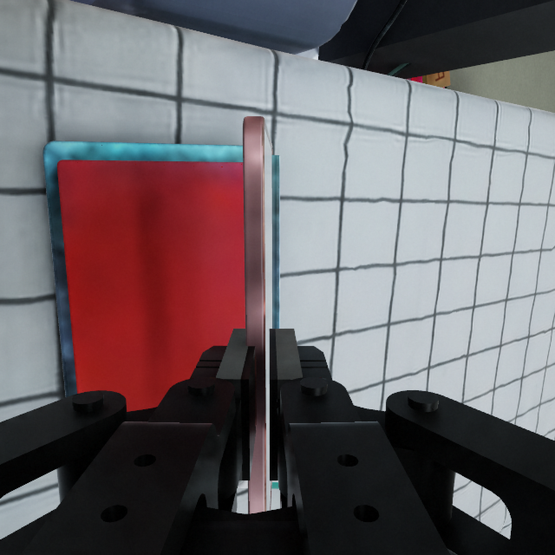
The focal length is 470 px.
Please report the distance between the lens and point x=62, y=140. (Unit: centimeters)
17 cm
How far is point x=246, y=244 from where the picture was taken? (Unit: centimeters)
11 cm
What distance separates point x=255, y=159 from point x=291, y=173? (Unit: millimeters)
131 mm
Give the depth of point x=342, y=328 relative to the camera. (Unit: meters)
0.27 m
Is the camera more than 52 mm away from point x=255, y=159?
yes
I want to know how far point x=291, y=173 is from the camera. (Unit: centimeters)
23 cm
